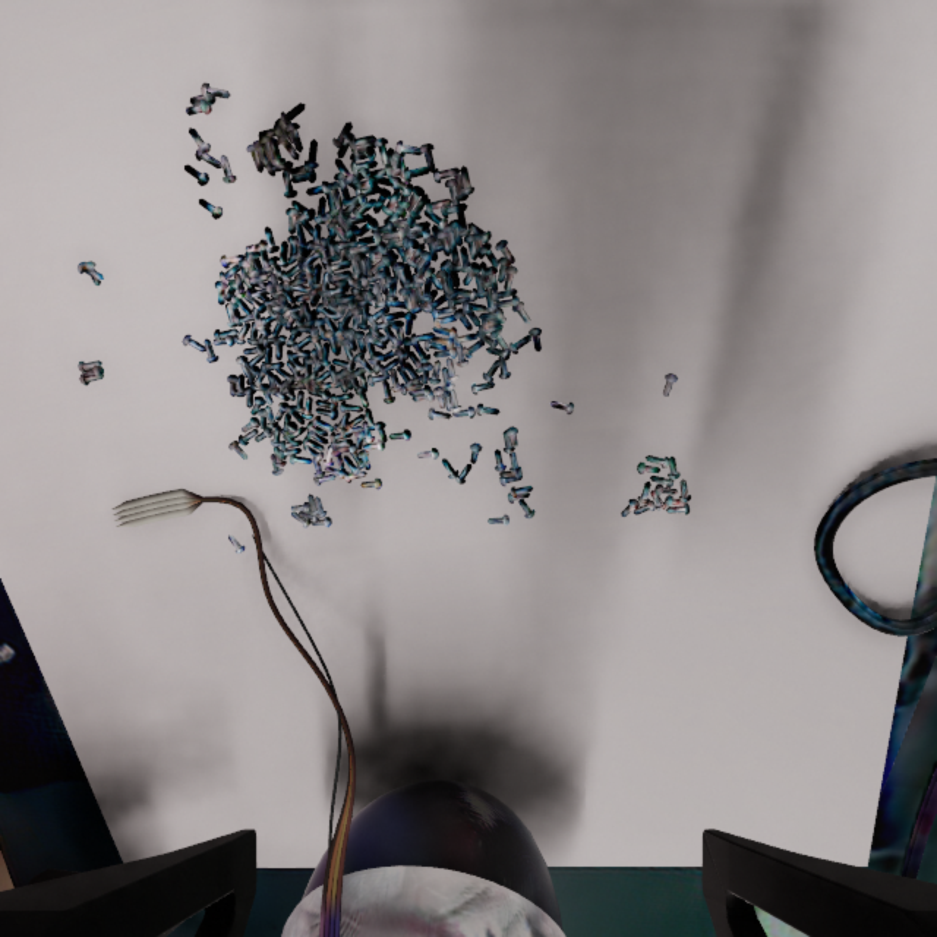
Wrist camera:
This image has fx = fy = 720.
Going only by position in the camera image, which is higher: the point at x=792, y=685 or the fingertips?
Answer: The point at x=792, y=685 is higher in the camera image.
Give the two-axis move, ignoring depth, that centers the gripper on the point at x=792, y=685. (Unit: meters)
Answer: Roughly 0.121m right and 0.000m up.
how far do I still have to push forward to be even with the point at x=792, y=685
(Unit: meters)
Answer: Roughly 0.115m ahead of the tips.
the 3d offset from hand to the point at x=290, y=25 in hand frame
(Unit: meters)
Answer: The move is 0.051m left, 0.206m up and 0.043m forward.
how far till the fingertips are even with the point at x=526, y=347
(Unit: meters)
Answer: I'd say 0.072m.
